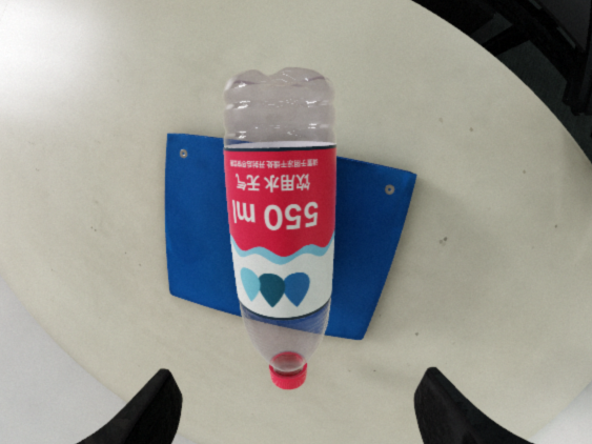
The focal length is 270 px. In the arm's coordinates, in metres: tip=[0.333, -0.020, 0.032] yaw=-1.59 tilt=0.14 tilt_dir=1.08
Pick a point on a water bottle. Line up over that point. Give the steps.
Water bottle: at (298, 260)
Spot straight below the gripper: (310, 312)
Offset right in the picture ≈ -0.007 m
Offset up in the picture ≈ 0.036 m
Picture right, in the arm's axes = (cos(yaw), sin(yaw)) = (cos(-1.59), sin(-1.59)) = (-0.019, -1.000)
Picture up, in the arm's axes = (-sin(yaw), cos(yaw)) = (1.000, -0.019)
Move = offset right * picture right + offset up * picture up = -0.007 * (-0.019, -1.000) + 0.036 * (1.000, -0.019) = (0.036, 0.006) m
New position = tip + move = (0.333, -0.020) + (0.036, 0.006) = (0.369, -0.014) m
Distance to move = sqrt(0.036^2 + 0.006^2) = 0.036 m
Lined up before moving (within 0.02 m)? 0.036 >= 0.02, so no
